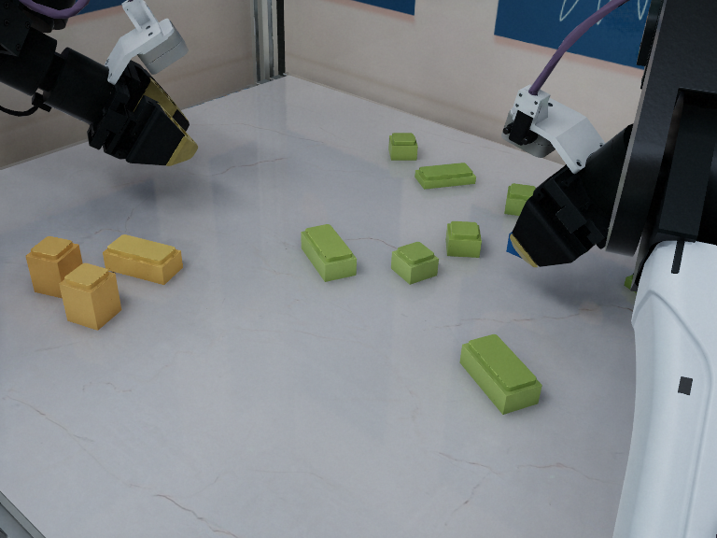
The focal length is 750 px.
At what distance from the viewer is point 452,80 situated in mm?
1025

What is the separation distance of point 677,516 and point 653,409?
0.032 meters

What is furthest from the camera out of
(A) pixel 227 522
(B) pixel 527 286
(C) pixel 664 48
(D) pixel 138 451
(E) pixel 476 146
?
(E) pixel 476 146

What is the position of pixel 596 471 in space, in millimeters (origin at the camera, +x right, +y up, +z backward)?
(163, -139, -516)

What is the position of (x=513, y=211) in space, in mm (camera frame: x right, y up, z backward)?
(167, 62, -811)

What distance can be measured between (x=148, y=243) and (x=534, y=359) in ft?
1.187

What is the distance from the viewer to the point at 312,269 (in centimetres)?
71.3

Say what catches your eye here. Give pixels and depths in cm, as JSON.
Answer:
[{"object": "small yellow-orange toy brick", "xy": [84, 308], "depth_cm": 61.7}, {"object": "long yellow toy brick", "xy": [122, 257], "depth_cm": 68.5}, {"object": "long green toy brick", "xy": [498, 378], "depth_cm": 55.9}, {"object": "small green toy brick", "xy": [462, 233], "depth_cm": 73.0}]

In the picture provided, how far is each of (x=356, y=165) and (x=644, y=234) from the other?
2.092 feet

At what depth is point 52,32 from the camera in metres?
0.932

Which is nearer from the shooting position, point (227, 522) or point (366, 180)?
point (227, 522)

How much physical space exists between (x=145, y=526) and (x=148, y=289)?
261mm

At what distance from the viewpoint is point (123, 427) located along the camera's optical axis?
536mm

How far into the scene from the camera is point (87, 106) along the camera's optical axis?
27.42 inches

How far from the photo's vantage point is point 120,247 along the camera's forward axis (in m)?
0.689

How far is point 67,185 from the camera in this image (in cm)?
83.9

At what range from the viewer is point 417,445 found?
0.531 meters

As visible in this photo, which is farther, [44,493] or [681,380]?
[44,493]
